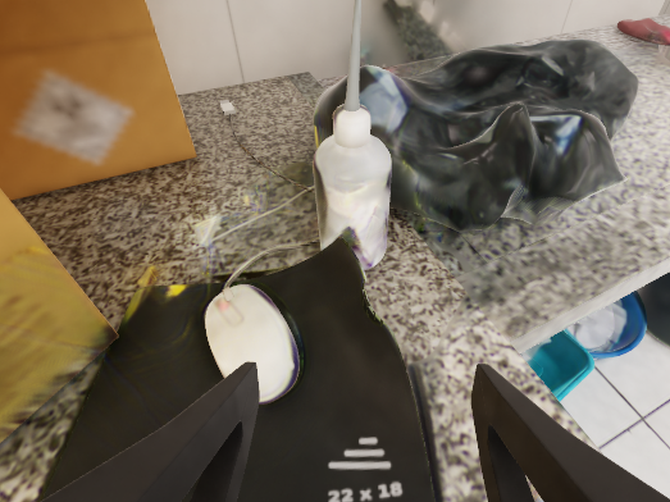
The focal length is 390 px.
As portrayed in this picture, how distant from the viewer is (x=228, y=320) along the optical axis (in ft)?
0.890

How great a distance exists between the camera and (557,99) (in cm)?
39.7

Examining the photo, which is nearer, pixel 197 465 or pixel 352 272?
pixel 197 465

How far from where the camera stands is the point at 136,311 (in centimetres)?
31.6

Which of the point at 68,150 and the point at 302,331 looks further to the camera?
the point at 68,150

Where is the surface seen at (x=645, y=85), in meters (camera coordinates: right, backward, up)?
(0.510, -0.585, 0.273)

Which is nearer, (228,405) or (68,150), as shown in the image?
(228,405)

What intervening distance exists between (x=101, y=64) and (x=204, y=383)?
0.296 meters

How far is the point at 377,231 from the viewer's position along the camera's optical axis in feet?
0.991

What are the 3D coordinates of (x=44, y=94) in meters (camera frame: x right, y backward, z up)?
(-0.255, -0.362, 0.141)

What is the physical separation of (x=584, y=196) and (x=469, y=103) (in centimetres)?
17.2

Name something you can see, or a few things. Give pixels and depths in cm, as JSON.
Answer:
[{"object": "white squeeze bottle", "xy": [354, 202], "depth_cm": 27.3}, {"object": "crumpled black plastic bag", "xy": [483, 156], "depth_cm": 29.6}, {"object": "white computer mouse", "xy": [258, 324], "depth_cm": 26.6}, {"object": "red cloth", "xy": [632, 27], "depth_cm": 72.1}]

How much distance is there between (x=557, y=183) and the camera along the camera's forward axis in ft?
0.993

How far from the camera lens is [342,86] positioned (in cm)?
34.7

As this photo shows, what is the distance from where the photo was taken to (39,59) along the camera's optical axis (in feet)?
1.124

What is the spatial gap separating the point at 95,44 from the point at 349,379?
352 millimetres

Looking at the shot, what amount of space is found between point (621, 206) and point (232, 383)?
0.424 m

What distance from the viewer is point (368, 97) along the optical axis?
1.105ft
